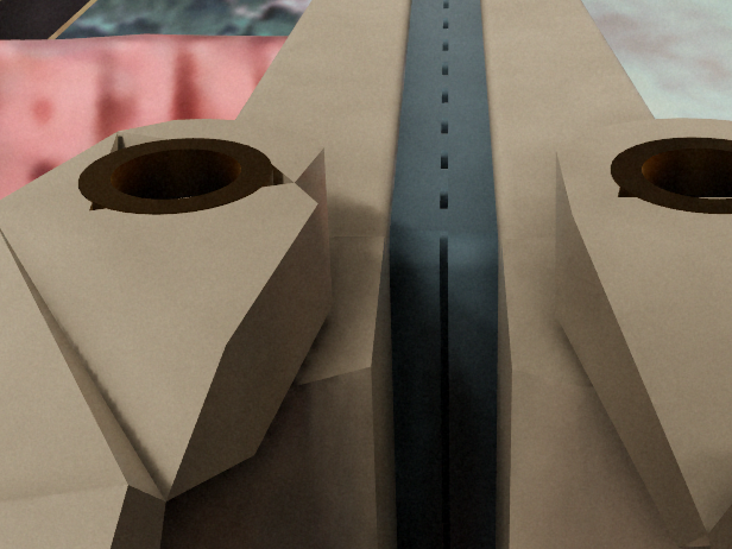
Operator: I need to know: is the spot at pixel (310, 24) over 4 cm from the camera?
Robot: yes
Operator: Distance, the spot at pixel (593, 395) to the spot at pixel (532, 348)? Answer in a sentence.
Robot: I'd say 0.3 cm.
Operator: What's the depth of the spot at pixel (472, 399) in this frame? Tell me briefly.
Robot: About 5.3 cm.
